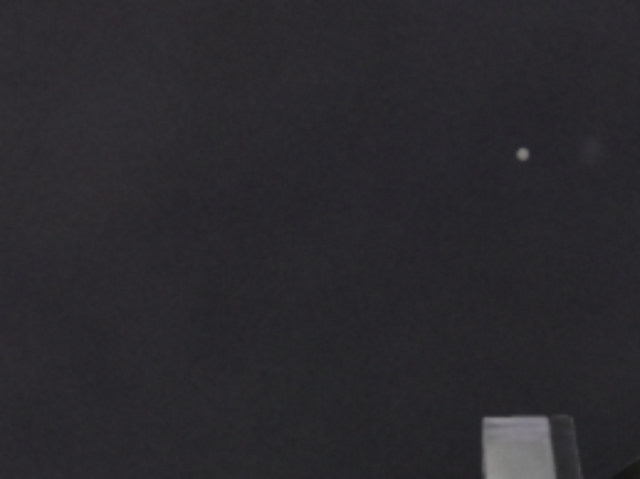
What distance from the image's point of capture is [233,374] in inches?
8.75

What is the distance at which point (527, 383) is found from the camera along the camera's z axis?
0.220m

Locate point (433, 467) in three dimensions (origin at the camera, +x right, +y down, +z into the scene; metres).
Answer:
(0.012, 0.023, 0.222)

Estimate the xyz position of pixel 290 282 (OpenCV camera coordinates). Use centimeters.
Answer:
(-0.3, 0.4, 22.0)

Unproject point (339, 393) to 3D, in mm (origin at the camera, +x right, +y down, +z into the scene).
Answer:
(2, 16, 222)

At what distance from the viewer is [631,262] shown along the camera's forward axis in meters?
0.217

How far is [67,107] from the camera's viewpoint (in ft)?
0.718

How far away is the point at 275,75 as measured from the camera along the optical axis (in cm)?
21.6

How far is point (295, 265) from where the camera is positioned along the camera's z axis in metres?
0.220

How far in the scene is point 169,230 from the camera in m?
0.220

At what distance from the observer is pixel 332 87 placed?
21.6 cm

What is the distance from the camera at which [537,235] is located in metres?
0.217
